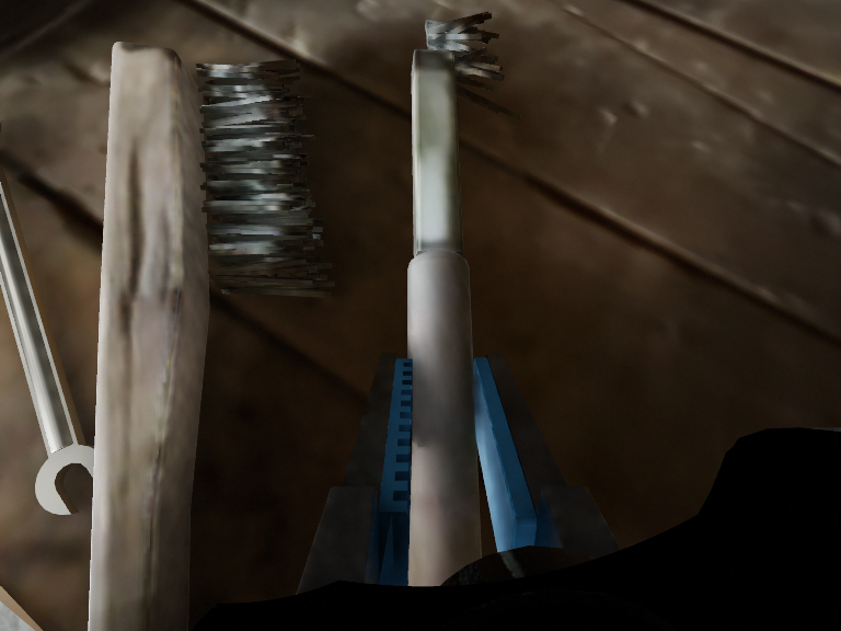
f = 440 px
how far left or right do the fingers have to go to be in line with the silver combination wrench
I need it in millimetres.
141 mm to the left
What move do the gripper fingers need, in their own frame, to reach the wooden wire brush at column 149, row 427 (millimetres)?
83 mm to the left, then 22 mm down, then 14 mm forward
How far in front of the tool tip does the silver combination wrench sit along the gripper's axis, ignoring sideways offset (millimetres)?
49 mm
